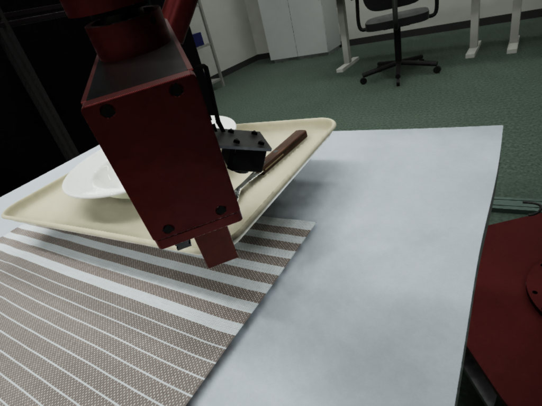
Could you estimate how far the fork at (291, 140) is from the camera? Use a full sentence.
Answer:
The fork at (291, 140) appears at a camera distance of 0.418 metres.
Between point (536, 403) and point (124, 167), which is nearer the lens? Use a full sentence.
Answer:
Between point (124, 167) and point (536, 403), the lens is nearest to point (124, 167).
What's the range from the camera to point (60, 124)? Use a full sentence.
Answer:
The camera sees point (60, 124) at a depth of 1.334 metres.
How far does the camera sit from point (79, 359)? Use a full sentence.
Answer:
Point (79, 359) lies at roughly 0.286 metres from the camera.
Depth to point (125, 303), please. Use a full sentence.
Answer:
The estimated depth of point (125, 303) from the camera is 0.333 metres.
In three-dimensional space, how far apart are the fork at (291, 140) and point (60, 124)? Use a full sentence.
Answer:
Going straight from the fork at (291, 140) to point (60, 124) covers 1.240 metres.
Quick one: depth of point (15, 236)? Use a full sentence.
Answer:
Point (15, 236) lies at roughly 0.518 metres from the camera.
Give me the depth of point (199, 245). Use a full sentence.
Answer:
Along the camera's viewing axis, point (199, 245) is 0.251 metres out.
